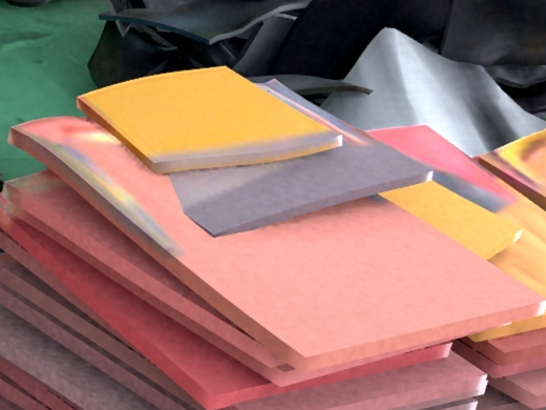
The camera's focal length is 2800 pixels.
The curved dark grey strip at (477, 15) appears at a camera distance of 89.5 cm.
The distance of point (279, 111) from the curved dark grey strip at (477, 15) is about 26.8 cm.
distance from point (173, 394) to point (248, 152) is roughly 5.9 cm
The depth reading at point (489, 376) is 64.1 cm.
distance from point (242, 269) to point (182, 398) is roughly 3.1 cm
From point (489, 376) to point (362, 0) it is 27.0 cm.
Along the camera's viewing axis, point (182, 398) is 58.7 cm out.
